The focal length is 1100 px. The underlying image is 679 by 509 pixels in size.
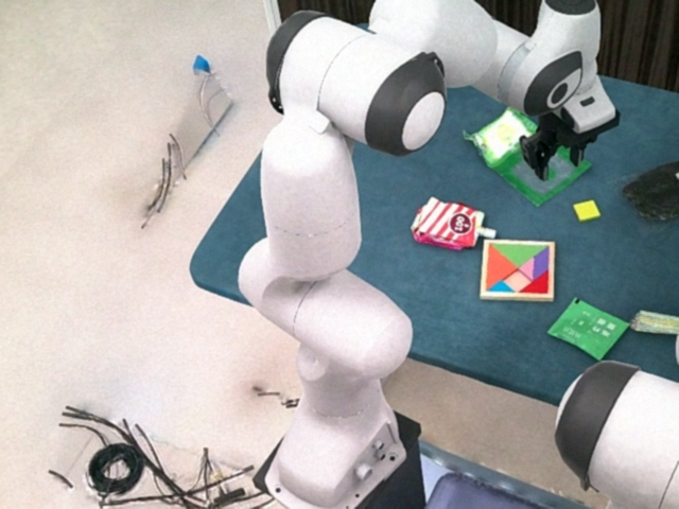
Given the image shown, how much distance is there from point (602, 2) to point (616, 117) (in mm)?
751

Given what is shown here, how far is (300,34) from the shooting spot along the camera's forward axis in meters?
1.194

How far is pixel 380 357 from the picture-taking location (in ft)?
4.347

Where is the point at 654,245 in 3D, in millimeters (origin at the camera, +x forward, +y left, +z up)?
(1840, -526, 15)

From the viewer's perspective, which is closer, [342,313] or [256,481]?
[342,313]

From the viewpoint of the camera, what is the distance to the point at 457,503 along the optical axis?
61.72 inches

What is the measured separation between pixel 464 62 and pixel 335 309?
33.2 cm

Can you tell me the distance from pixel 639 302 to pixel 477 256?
27.6 cm

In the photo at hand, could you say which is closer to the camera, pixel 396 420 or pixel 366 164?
pixel 396 420

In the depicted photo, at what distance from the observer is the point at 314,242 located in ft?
4.052

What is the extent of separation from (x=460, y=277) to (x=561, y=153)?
1.072 ft

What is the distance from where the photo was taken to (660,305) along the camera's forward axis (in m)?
1.766

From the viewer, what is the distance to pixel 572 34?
1471 mm

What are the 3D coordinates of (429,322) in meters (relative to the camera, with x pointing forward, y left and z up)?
(1.798, -0.146, -0.112)

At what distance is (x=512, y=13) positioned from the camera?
2.469 m

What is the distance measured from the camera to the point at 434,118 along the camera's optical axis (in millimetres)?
1153

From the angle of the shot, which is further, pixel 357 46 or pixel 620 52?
pixel 620 52
